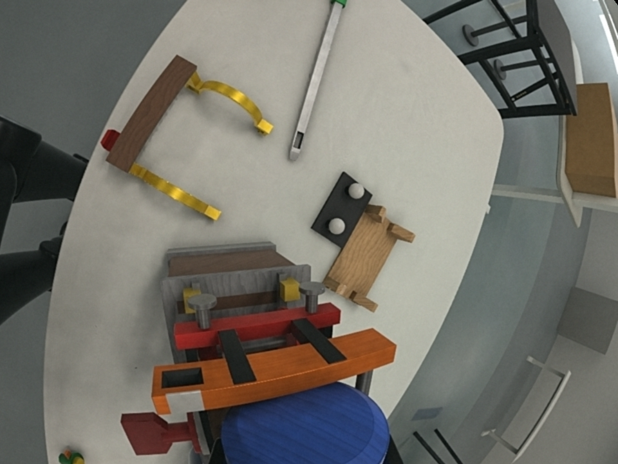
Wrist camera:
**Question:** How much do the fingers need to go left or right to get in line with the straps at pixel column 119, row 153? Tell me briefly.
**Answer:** 6.0 in to the left, more or less.

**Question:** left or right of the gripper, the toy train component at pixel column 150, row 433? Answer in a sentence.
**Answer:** For the toy train component at pixel column 150, row 433, it's left.

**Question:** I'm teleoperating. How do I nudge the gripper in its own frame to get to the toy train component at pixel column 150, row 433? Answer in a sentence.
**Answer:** Go 4.2 in to the left, 2.0 in down and 1.8 in forward.

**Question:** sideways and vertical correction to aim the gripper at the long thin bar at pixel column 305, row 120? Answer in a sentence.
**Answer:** The move is 0.5 in to the right and 8.4 in up.

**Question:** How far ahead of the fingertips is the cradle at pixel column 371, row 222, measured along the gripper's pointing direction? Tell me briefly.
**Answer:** It's 10.1 in.

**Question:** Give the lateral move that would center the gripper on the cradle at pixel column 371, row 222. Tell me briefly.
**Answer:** 3.9 in to the right or so.

